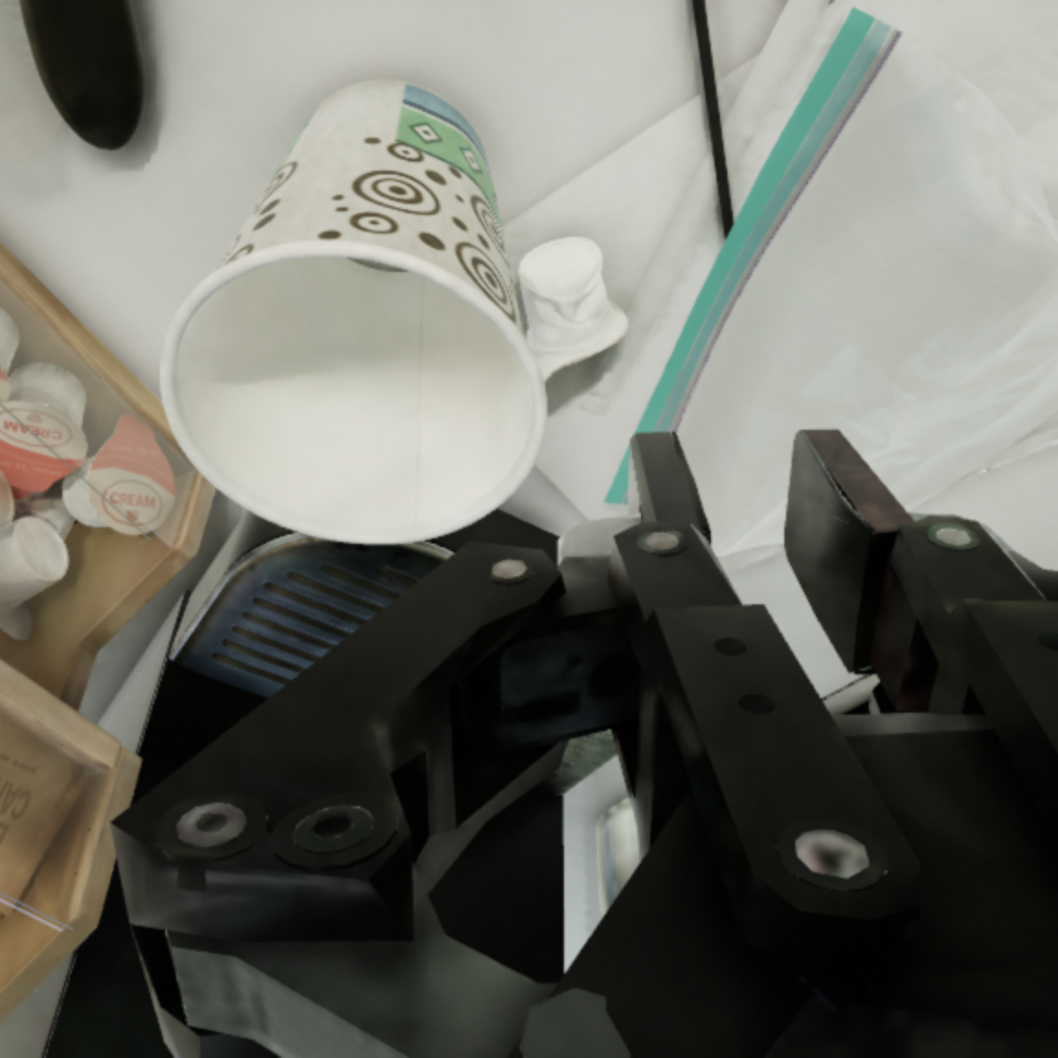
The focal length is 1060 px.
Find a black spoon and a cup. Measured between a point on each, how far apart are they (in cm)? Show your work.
Black spoon: at (92, 48), depth ≈ 27.9 cm
Cup: at (331, 359), depth ≈ 31.0 cm
Offset across the image ≈ 9.6 cm
Depth offset = 31.0 − 27.9 = 3.1 cm
Distance = √(offset across the image² + depth offset²) = √(9.6² + 3.1²) = 10.1 cm
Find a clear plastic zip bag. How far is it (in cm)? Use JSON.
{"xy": [934, 186], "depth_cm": 28.8}
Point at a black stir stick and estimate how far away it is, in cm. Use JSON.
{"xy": [706, 57], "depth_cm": 29.2}
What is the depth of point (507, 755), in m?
0.125
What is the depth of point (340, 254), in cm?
21.5
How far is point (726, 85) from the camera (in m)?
0.302
